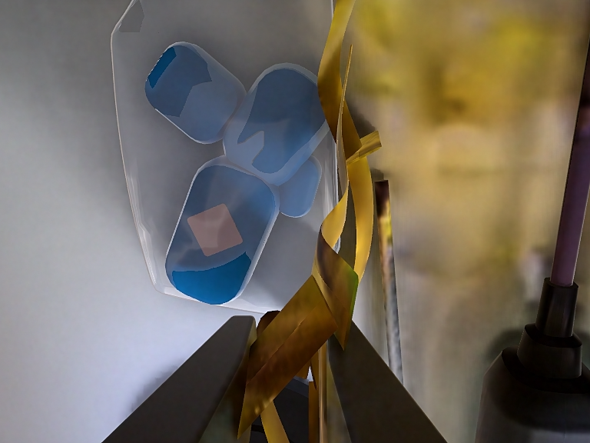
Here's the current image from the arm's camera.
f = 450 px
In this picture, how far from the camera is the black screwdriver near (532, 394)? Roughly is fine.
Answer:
12 centimeters
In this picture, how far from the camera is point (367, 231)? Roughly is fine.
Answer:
13 centimeters
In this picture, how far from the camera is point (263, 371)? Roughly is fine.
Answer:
7 centimeters
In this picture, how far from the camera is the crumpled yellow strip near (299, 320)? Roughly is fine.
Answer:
7 centimeters
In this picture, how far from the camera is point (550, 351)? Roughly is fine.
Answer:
12 centimeters
